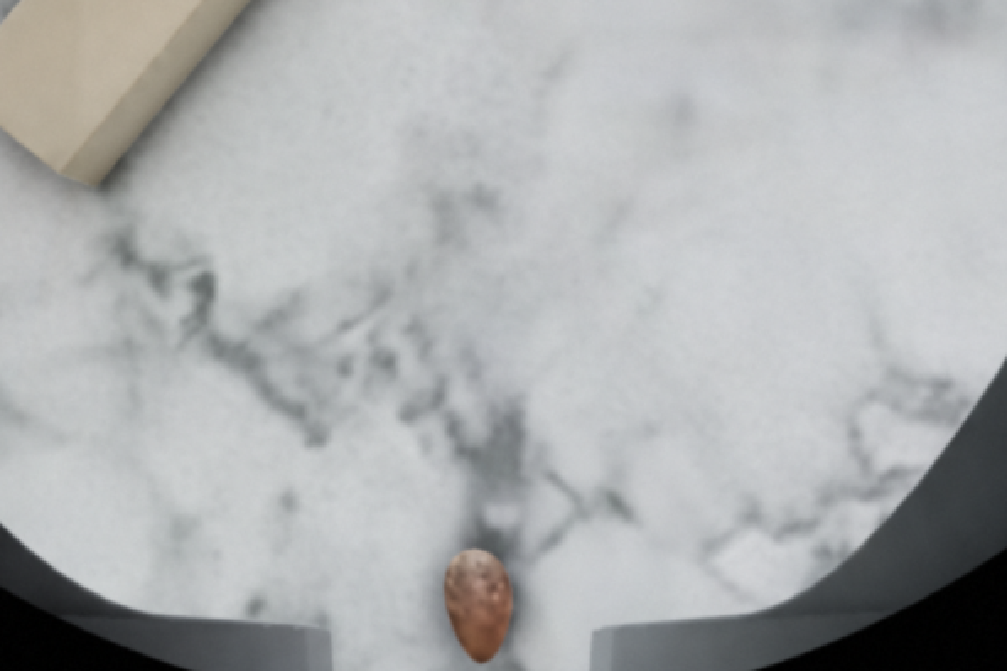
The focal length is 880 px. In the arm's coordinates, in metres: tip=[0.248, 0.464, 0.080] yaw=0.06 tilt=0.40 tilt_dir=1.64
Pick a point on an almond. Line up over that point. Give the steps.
Almond: at (471, 570)
Going straight down, the gripper lands at: (463, 578)
Gap right in the image ≈ 0.001 m
Gap up in the image ≈ 0.001 m
Image right, in the arm's axes = (cos(yaw), sin(yaw)) = (cos(0.06), sin(0.06)) = (0.998, 0.060)
Image up, in the arm's axes = (-sin(yaw), cos(yaw)) = (-0.060, 0.998)
Move = gap right * image right + gap up * image up = 0.001 * (0.998, 0.060) + 0.001 * (-0.060, 0.998) = (0.001, 0.001) m
Goal = tip + move = (0.248, 0.464) + (0.001, 0.001) = (0.249, 0.465) m
Distance to move = sqrt(0.001^2 + 0.001^2) = 0.001 m
Lined up to begin with (within 0.02 m)? 0.001 < 0.02, so yes
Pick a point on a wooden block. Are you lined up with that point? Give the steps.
Wooden block: at (135, 16)
Going straight down, the gripper lands at: (463, 578)
Gap right in the image ≈ -0.056 m
Gap up in the image ≈ 0.097 m
Image right, in the arm's axes = (cos(yaw), sin(yaw)) = (cos(0.06), sin(0.06)) = (0.998, 0.060)
Image up, in the arm's axes = (-sin(yaw), cos(yaw)) = (-0.060, 0.998)
Move = gap right * image right + gap up * image up = -0.056 * (0.998, 0.060) + 0.097 * (-0.060, 0.998) = (-0.062, 0.093) m
Goal = tip + move = (0.248, 0.464) + (-0.062, 0.093) = (0.186, 0.557) m
Distance to move = sqrt((-0.062)^2 + 0.093^2) = 0.112 m
Lined up (within 0.02 m)? 0.112 >= 0.02, so no
